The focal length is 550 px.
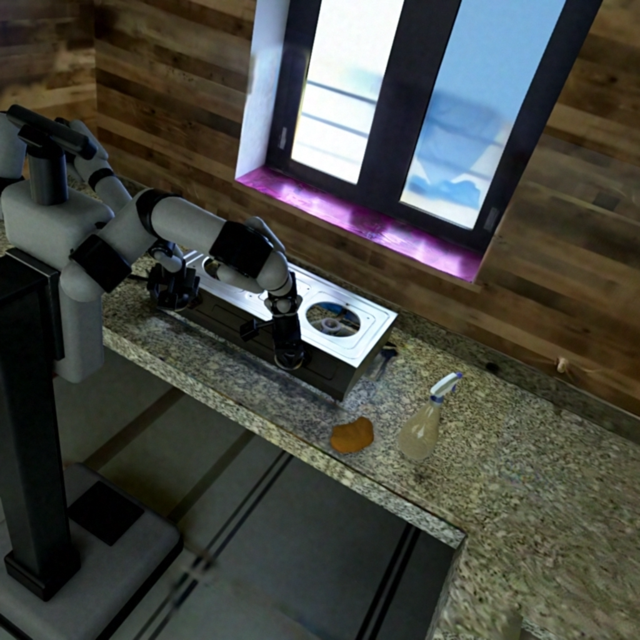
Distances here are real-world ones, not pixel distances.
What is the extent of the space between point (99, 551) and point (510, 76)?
6.038 feet

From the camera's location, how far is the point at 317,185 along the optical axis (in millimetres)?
1936

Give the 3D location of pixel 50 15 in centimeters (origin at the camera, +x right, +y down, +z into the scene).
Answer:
(-82.4, -93.1, 166.9)

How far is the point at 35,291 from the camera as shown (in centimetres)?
101.0

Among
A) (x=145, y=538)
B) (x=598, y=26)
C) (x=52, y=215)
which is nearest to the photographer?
(x=52, y=215)

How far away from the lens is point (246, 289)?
2.988 feet

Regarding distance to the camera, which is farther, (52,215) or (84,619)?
(84,619)

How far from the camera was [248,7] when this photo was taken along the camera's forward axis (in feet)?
5.097

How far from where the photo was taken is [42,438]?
1224 mm

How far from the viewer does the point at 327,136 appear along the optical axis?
1845mm

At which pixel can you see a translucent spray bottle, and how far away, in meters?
(426, 428), 1.333 meters

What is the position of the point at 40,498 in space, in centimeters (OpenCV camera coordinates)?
(-67.6, 43.2, 132.1)

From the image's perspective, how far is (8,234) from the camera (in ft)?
3.457

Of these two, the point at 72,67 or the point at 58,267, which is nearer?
the point at 58,267

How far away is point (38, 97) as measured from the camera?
5.749 feet

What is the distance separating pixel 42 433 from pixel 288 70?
1322 mm

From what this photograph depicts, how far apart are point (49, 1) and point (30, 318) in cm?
117.1

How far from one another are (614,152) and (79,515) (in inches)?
72.33
